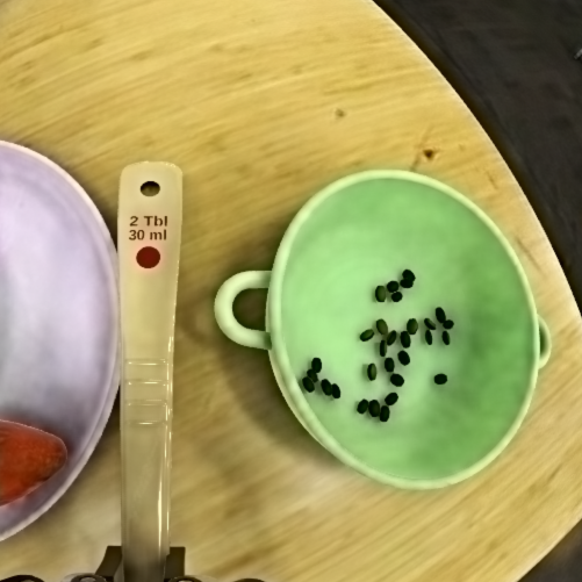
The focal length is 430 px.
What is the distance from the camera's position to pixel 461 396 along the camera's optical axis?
9.61 inches

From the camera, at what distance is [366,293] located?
0.824 ft

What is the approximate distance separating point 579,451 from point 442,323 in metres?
0.167

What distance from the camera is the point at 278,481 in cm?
21.3

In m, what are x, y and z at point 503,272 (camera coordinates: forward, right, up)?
(0.236, 0.124, 0.017)

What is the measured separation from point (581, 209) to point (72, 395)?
197.6cm

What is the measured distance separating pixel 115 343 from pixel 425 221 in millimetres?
186

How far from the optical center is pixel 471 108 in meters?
1.517

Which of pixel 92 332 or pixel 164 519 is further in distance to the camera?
pixel 92 332

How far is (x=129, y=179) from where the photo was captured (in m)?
0.182

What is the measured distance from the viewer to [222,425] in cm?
21.3

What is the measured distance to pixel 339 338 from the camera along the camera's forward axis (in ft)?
0.786

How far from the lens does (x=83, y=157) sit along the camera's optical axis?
0.234 metres

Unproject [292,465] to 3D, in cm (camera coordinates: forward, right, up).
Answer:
(21.8, 0.3, -9.1)

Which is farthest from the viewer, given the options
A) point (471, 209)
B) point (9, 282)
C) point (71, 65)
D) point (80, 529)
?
point (71, 65)

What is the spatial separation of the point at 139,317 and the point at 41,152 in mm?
150
